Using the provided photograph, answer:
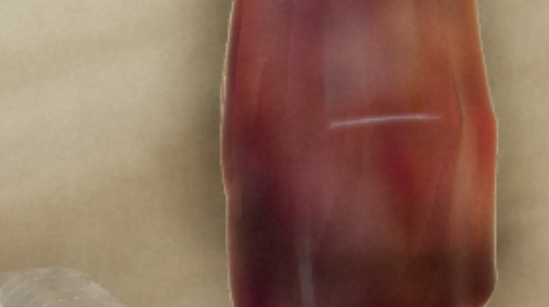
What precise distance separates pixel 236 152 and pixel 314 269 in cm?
2.3

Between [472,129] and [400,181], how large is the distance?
1.7 centimetres

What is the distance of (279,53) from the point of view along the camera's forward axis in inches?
5.09

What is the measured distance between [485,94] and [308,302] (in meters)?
0.05

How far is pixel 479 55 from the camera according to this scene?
5.51 inches

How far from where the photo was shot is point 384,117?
0.13 metres

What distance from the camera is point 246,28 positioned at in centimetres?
13.4

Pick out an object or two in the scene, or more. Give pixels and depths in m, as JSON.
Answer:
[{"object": "dark red pepper", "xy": [382, 113], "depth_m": 0.128}]

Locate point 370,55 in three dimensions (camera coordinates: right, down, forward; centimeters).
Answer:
(1.5, -1.5, 12.8)

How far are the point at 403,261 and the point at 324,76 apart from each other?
0.106 feet

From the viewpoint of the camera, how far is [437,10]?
0.432 ft

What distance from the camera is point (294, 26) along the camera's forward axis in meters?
0.13

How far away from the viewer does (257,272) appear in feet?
0.45

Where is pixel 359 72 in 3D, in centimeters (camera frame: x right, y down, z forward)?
(1.3, -1.2, 12.8)

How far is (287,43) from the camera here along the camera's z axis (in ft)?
0.42
